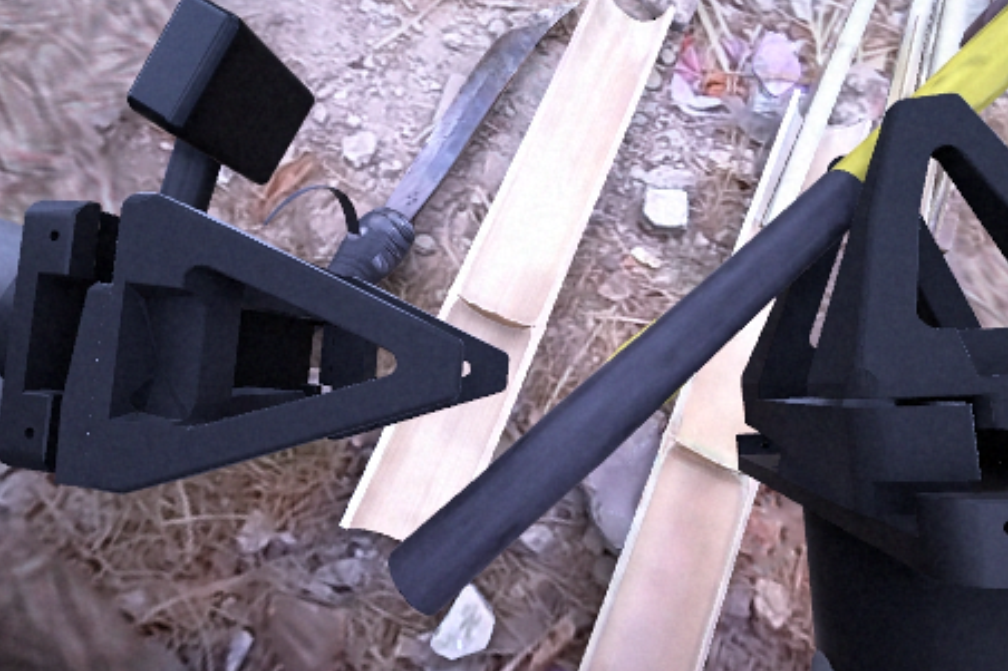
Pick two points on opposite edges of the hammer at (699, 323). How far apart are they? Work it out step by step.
True span: about 16.5 cm
Edges: (401, 593), (864, 176)
Span in pixels = sqrt((864 - 401)^2 + (593 - 176)^2) = 623 px
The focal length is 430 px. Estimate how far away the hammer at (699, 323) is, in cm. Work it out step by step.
Distance from the camera = focal length * true span / span in pixels = 430 * 16.5 / 623 = 11.4 cm
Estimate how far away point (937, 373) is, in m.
0.084
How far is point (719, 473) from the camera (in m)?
0.326
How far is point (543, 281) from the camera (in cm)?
34.5
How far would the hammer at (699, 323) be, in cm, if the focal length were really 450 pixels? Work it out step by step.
Distance from the camera = focal length * true span / span in pixels = 450 * 16.5 / 623 = 11.9 cm
